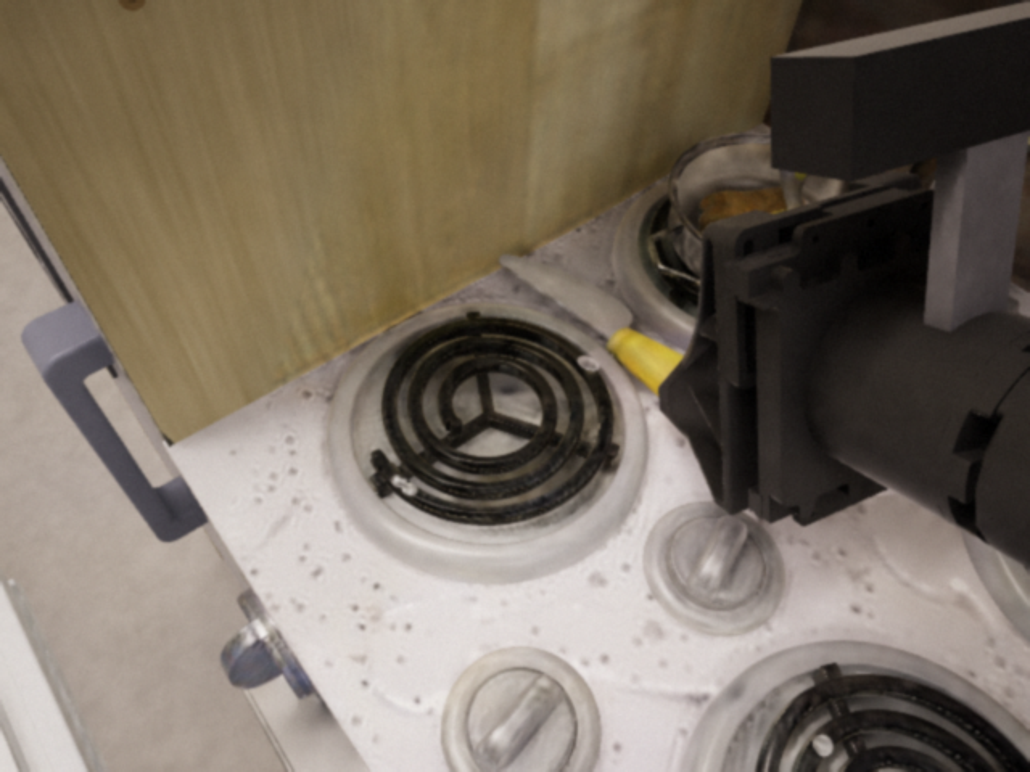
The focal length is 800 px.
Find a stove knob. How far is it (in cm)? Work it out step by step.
Position in the image: (731, 579)
Endpoints: (666, 563), (764, 563)
Size in the image = 764 − 666 = 98 px
True size ≈ 3.7 cm
Depth = focal length × true size / size in the image = 800 × 3.7 / 98 = 30.2 cm
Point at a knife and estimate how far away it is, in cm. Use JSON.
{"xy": [581, 298], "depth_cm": 37.9}
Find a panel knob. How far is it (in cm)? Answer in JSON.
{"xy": [253, 668], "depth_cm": 33.8}
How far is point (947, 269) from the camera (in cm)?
19.6
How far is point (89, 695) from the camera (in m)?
0.85
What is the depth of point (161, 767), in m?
0.81
